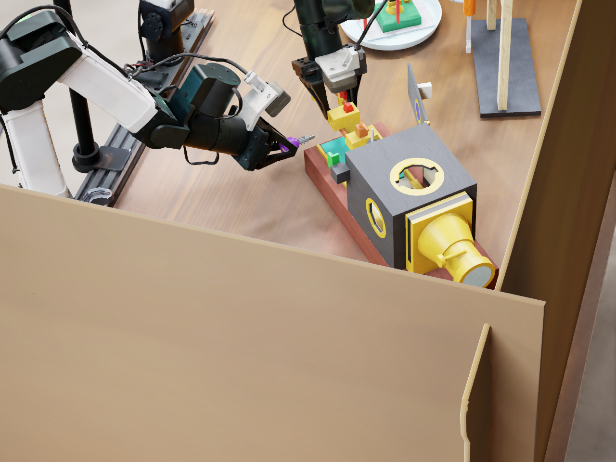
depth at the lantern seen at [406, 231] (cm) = 205
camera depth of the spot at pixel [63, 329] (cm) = 128
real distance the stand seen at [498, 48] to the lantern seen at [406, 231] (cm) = 59
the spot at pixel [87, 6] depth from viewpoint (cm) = 394
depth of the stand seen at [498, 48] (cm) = 250
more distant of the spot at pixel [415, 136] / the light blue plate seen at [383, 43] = light blue plate seen at [383, 43]
